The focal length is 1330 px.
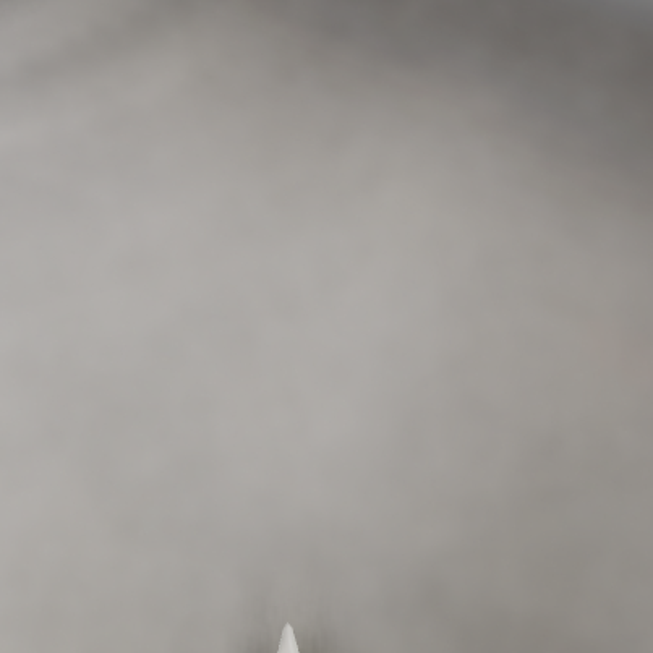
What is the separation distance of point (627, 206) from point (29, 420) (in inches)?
2.74

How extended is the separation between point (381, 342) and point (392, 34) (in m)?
0.035

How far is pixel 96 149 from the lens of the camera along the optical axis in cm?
14.9

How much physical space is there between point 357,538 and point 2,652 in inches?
1.58

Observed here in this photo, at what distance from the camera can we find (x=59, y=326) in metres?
0.146

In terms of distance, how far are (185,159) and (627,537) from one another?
6.4 cm

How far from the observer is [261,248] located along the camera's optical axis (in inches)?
5.78

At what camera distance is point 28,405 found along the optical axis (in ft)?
0.476

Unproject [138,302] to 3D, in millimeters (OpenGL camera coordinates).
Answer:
(-21, 3, -146)

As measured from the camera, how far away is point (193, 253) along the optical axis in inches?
5.78

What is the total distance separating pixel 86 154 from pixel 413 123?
37mm

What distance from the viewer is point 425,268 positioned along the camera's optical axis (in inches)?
5.75

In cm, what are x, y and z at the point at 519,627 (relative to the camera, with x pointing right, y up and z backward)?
(2.1, -3.2, -14.1)

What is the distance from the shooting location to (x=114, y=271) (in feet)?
0.481

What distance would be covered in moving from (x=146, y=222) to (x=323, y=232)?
0.065 ft

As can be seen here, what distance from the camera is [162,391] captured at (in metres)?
0.145

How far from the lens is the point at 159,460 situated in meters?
0.144

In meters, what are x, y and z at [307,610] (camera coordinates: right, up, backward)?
(-0.002, -0.030, -0.141)
